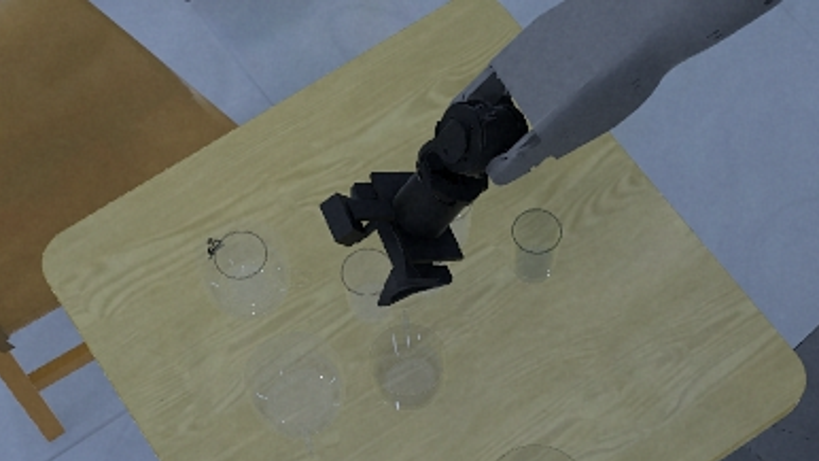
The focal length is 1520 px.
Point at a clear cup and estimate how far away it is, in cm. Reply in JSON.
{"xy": [304, 404], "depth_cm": 155.6}
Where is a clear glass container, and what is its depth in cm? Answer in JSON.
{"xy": [395, 357], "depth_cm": 156.5}
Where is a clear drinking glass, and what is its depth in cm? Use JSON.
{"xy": [535, 262], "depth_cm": 154.1}
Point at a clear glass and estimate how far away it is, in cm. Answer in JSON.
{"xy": [245, 277], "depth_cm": 152.4}
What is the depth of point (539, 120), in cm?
131.6
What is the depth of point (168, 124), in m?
2.080
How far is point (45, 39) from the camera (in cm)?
214.1
